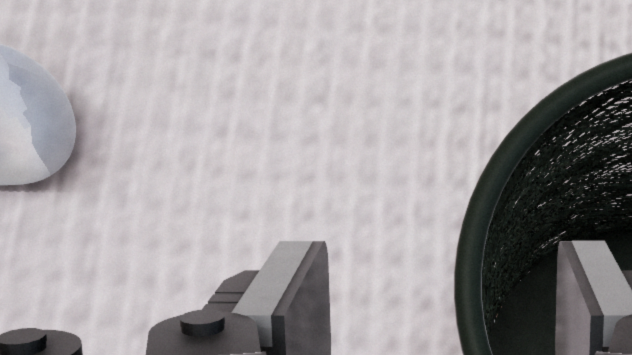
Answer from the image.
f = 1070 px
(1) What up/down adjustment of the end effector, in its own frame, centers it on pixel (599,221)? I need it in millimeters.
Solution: Down 14 mm.
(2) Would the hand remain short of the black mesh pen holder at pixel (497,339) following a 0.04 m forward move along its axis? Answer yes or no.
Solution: Yes.
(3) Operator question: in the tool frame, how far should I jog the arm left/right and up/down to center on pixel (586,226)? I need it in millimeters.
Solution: Right 35 mm and down 15 mm.
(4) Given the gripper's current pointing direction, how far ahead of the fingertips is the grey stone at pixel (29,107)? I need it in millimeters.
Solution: 107 mm.
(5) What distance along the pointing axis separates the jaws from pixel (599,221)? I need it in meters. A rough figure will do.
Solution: Approximately 0.11 m.
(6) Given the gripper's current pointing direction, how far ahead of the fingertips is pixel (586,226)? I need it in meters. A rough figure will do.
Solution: 0.11 m.
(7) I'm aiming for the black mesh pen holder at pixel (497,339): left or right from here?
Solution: right
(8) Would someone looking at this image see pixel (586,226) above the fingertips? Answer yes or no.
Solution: Yes.
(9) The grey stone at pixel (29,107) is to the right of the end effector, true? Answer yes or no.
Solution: No.
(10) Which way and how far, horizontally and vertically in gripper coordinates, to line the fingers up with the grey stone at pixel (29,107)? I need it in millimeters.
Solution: Left 102 mm and up 15 mm.
